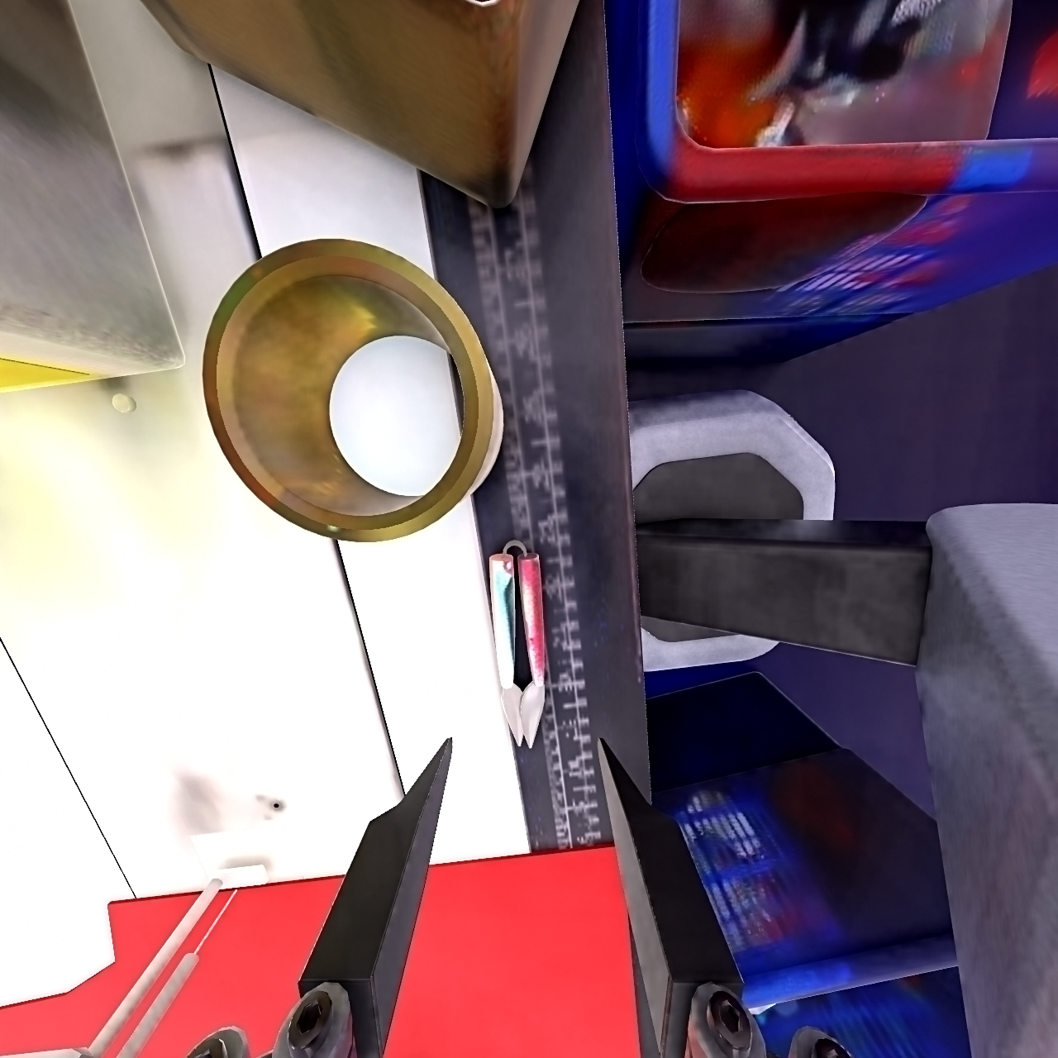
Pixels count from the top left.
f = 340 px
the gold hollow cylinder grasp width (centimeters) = 7.6
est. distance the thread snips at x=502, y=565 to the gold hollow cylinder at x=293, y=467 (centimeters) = 7.9
